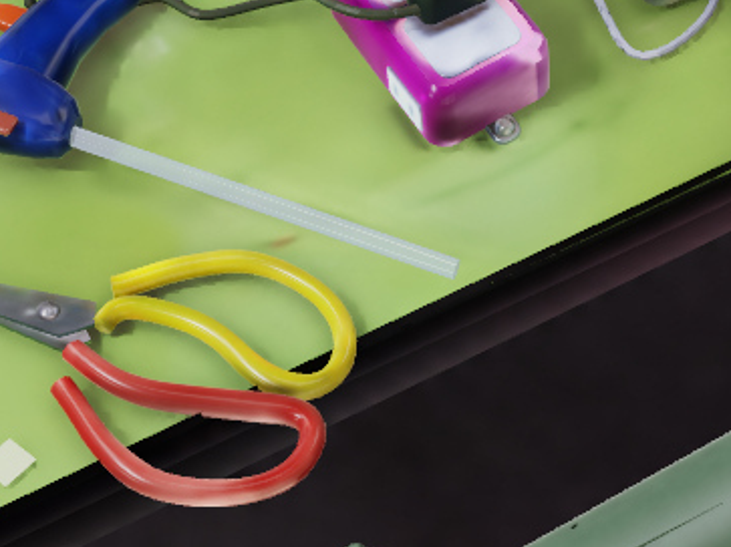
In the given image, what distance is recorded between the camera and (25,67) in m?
0.96

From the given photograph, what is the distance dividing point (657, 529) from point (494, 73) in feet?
1.46

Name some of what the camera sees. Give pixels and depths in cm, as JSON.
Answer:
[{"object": "blue glue gun", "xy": [63, 29], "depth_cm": 97.5}]

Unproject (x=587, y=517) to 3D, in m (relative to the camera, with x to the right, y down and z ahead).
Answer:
(0.051, 0.056, 0.541)

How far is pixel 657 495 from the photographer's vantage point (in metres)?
0.53

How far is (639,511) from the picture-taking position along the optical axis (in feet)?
1.73

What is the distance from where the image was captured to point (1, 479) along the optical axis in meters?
0.87

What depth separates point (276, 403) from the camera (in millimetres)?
877

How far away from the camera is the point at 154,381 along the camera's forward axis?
2.904ft

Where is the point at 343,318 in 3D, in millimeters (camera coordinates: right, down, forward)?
(-8, 17, 899)

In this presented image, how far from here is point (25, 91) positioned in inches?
37.35

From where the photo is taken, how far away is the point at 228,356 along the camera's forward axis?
2.930ft
